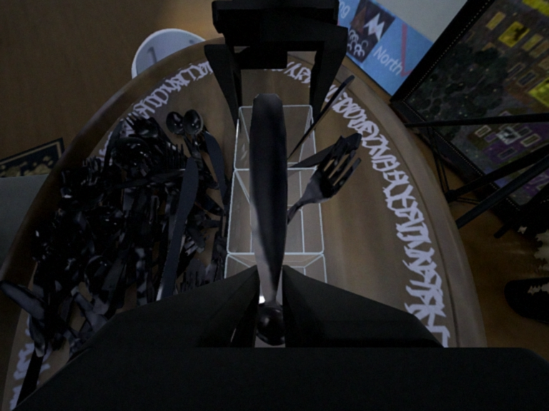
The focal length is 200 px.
Prompt: Estimate how far the black fork at (321, 181) sits to the left or right of the gripper tips.
Response: Approximately 3.9 centimetres right.

Prompt: depth from camera for the black fork at (321, 181)
Response: Roughly 15.7 centimetres from the viewpoint.

Prompt: Wrist camera view: which way, up or down, to aim the gripper at the black fork at (321, 181)?
Response: The gripper should go up.

